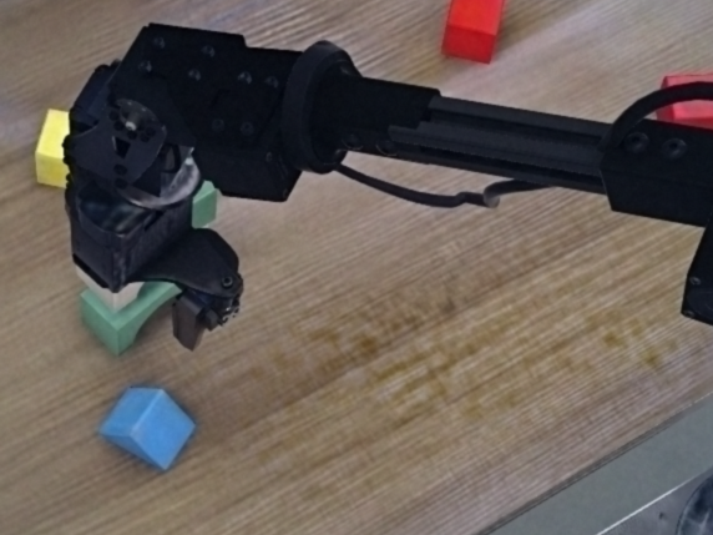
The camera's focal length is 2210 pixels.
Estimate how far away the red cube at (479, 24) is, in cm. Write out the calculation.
Real span ~ 2.9 cm
Opposite edges: (447, 17), (498, 28)
Span in pixels = sqrt((498 - 447)**2 + (28 - 17)**2) = 52 px
Distance from the camera = focal length * real span / span in pixels = 2210 * 2.9 / 52 = 123.2 cm
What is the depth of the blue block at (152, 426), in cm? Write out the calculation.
Real span ~ 4.1 cm
Opposite edges: (117, 403), (182, 446)
Span in pixels = sqrt((182 - 117)**2 + (446 - 403)**2) = 78 px
Distance from the camera = focal length * real span / span in pixels = 2210 * 4.1 / 78 = 116.2 cm
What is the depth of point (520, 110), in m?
0.807
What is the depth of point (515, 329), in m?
1.170
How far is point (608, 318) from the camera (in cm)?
117.8
